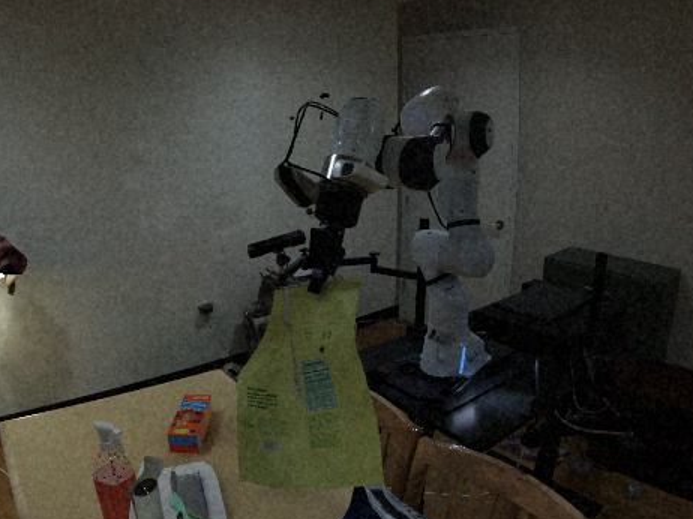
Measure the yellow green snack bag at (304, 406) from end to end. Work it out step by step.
Actual size ≈ 32.9 cm
Edges: (292, 288), (313, 490)
Size in pixels = √((313 - 292)² + (490 - 288)²) = 203 px
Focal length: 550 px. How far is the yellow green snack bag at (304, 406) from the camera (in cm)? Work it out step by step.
Distance from the camera = focal length · actual size / size in pixels = 550 · 32.9 / 203 = 89.1 cm
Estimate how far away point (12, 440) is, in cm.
128.7
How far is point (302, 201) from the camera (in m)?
0.962
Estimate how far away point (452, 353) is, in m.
1.416
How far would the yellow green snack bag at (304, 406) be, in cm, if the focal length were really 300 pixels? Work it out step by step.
Distance from the camera = focal length · actual size / size in pixels = 300 · 32.9 / 203 = 48.6 cm
